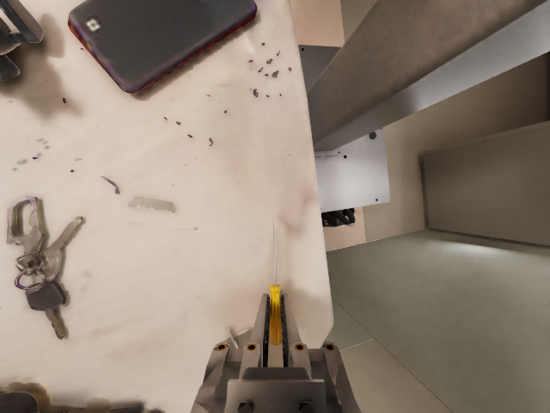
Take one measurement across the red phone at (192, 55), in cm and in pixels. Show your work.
True span ≈ 15.4 cm
Edges: (136, 93), (255, 15)
Span in the image = √((255 - 136)² + (93 - 15)²) = 142 px
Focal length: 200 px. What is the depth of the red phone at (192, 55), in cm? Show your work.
Distance = focal length · true span / span in the image = 200 · 15.4 / 142 = 21.7 cm
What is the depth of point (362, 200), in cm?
71.4
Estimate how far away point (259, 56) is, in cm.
22.7
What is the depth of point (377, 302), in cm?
56.3
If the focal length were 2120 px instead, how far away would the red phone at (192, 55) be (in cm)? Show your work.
Distance = focal length · true span / span in the image = 2120 · 15.4 / 142 = 229.9 cm
